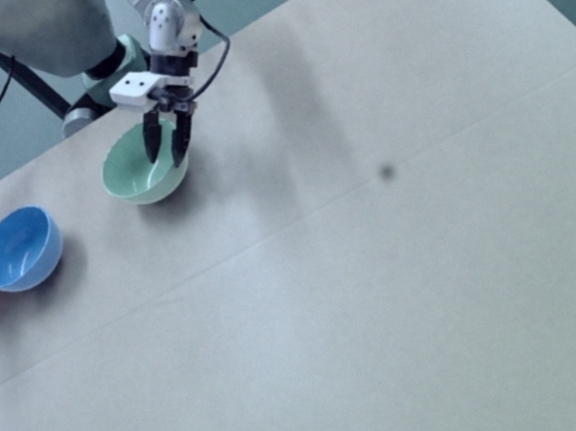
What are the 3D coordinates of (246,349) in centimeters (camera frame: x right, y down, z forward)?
(-4.8, 15.3, 65.4)

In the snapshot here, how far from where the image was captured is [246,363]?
645 millimetres

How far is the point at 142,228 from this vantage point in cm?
81.8

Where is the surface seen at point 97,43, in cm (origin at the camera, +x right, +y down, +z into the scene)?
(-34.2, -31.0, 103.3)

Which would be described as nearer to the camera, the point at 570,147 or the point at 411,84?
the point at 570,147

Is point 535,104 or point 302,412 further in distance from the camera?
point 535,104

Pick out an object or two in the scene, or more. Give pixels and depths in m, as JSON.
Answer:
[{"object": "blue bowl", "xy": [27, 263], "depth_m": 0.877}]

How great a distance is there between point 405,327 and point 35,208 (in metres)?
0.574

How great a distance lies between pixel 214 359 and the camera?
0.665 m

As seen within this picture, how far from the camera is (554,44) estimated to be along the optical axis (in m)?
0.682

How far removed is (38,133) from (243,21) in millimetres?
1014

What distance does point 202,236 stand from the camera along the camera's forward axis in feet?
2.507

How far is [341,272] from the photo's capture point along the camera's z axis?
2.139 feet

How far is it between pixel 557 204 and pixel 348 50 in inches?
14.71

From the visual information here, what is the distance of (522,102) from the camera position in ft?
2.170

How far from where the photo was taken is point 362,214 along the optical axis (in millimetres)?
678

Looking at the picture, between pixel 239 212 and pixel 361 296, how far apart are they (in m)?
0.216
